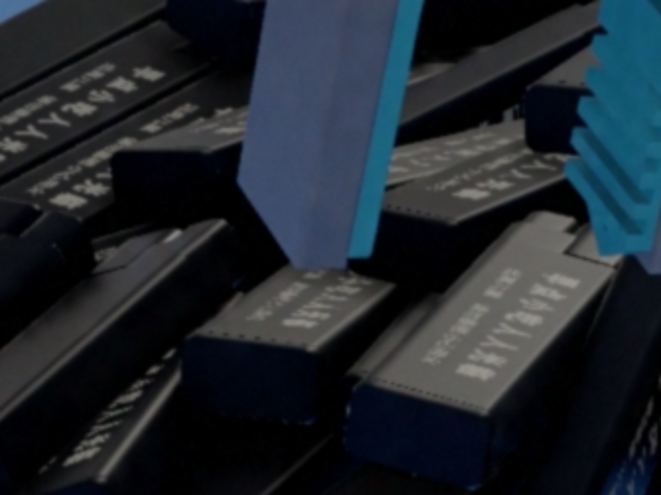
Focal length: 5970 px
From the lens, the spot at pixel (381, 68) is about 0.663 m away.
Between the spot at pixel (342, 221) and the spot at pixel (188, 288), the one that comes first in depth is the spot at pixel (342, 221).
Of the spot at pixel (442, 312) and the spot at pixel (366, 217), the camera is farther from the spot at pixel (442, 312).
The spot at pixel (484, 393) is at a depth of 0.790 m.
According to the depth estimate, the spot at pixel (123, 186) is 0.896 m from the camera.
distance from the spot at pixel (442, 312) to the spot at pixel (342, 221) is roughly 0.144 m
